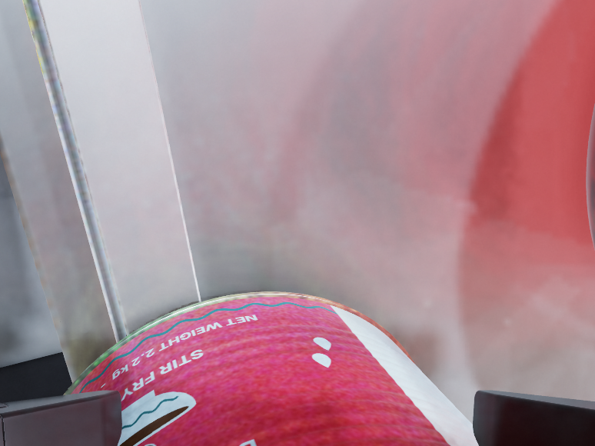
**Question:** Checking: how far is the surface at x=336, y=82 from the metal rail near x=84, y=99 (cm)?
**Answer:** 8.9 cm.

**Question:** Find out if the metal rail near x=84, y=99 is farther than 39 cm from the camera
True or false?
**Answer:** False.

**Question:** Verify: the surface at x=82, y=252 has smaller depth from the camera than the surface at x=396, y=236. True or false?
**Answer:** True.

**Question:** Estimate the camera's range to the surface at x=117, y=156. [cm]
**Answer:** 19.9 cm.

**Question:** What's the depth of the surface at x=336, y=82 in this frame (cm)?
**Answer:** 23.1 cm.

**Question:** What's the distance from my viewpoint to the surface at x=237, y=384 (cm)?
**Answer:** 16.3 cm.

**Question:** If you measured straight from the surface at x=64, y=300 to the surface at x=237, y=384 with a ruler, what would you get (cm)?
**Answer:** 9.6 cm.

